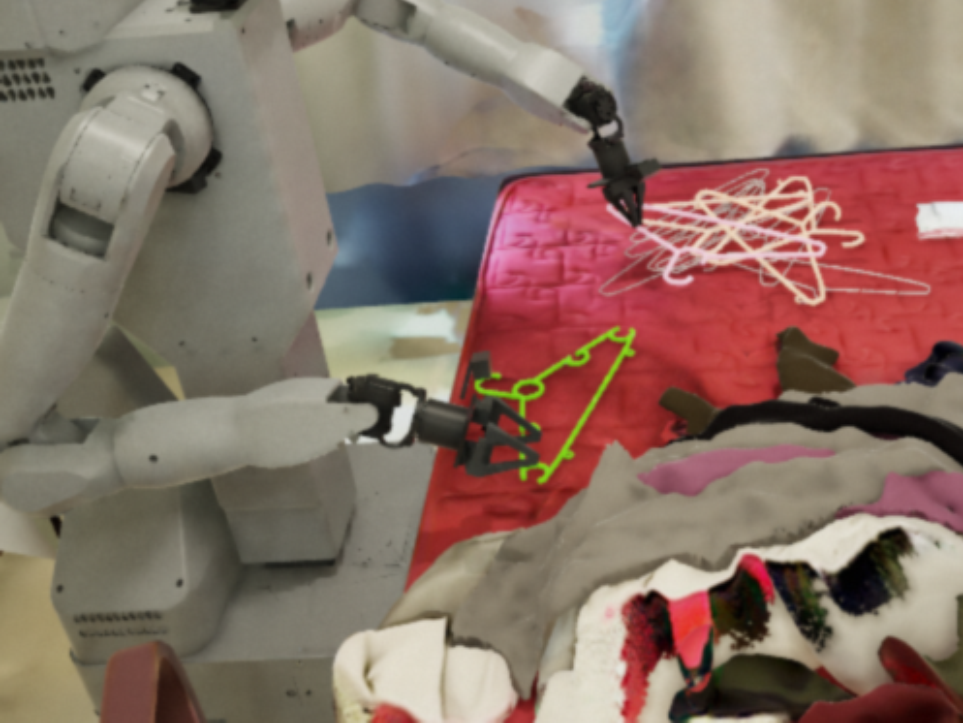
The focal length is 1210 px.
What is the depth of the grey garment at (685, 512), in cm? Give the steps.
Actual size ≈ 55.7 cm
Edge pixels: (451, 629), (854, 428)
Size in pixels = √((854 - 451)² + (629 - 428)²) = 450 px
Depth = focal length · actual size / size in pixels = 1210 · 55.7 / 450 = 149.8 cm
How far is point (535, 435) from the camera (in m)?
1.599
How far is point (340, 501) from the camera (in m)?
1.938
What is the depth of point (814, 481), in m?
1.442
